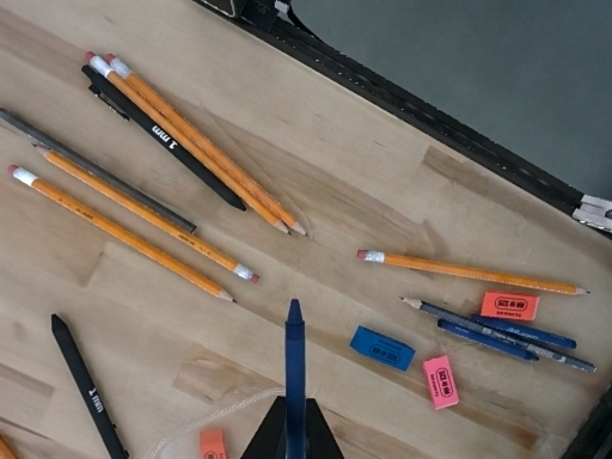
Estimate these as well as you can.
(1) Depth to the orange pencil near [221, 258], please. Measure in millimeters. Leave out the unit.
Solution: 233
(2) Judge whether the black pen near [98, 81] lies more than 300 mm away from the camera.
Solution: no
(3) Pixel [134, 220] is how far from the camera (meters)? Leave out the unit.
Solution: 0.235
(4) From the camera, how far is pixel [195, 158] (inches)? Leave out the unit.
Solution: 8.8
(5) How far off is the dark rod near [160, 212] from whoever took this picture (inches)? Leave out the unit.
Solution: 9.0
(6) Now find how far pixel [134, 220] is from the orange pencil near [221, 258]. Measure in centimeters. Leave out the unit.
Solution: 7.3
